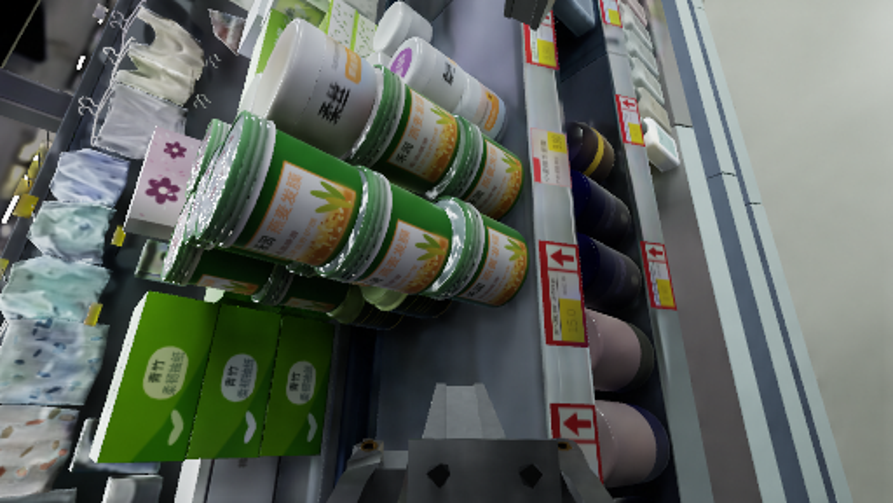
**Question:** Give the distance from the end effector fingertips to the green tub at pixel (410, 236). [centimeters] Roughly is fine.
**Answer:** 17 cm

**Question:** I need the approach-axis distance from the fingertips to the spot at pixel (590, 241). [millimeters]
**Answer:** 374 mm

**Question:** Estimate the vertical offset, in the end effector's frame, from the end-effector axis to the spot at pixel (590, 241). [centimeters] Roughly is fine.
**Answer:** 5 cm up

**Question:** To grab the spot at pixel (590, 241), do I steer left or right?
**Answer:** right

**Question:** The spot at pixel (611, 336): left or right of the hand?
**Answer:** right

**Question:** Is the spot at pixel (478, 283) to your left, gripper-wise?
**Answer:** no

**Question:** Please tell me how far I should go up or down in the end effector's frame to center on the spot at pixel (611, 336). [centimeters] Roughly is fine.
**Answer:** 6 cm down

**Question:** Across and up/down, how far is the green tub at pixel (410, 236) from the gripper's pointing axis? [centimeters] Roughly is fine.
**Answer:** 4 cm to the left, 7 cm up

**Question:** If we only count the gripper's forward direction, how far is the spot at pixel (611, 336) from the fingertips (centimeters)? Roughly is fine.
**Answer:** 31 cm

